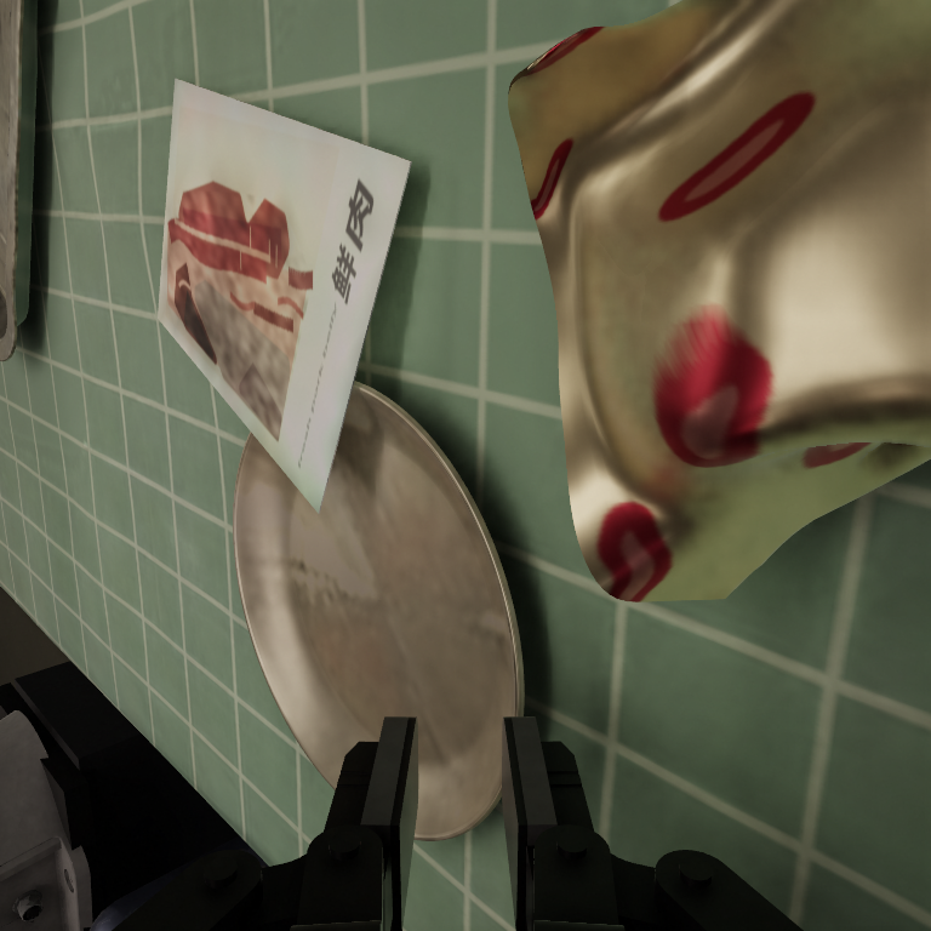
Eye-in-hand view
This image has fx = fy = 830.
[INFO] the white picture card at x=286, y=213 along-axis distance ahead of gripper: 102 mm.
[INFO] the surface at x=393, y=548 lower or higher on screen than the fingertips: Higher.
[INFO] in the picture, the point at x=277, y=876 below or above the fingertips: Below.
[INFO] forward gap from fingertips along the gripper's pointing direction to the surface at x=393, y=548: 80 mm.
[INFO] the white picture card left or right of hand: Left.
